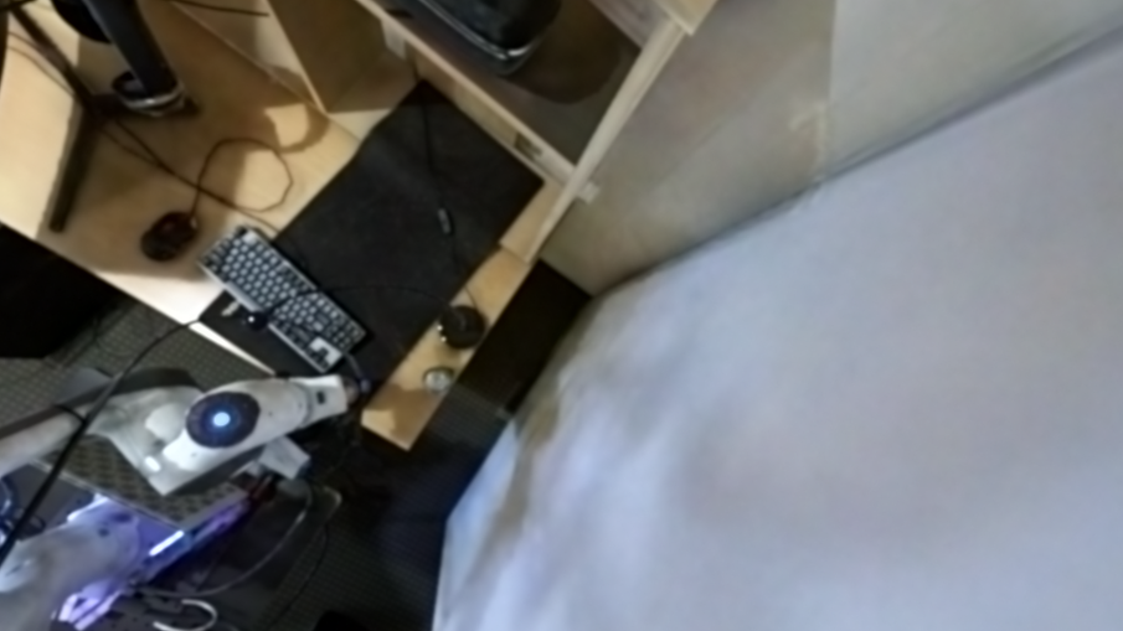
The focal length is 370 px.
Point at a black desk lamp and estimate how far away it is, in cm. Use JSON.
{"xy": [465, 326], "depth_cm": 95.1}
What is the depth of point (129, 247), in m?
0.803
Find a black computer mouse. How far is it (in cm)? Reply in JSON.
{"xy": [154, 243], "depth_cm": 78.2}
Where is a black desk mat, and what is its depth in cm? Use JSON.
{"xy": [345, 232], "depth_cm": 90.7}
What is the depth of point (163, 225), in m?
0.792
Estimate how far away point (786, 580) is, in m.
0.330
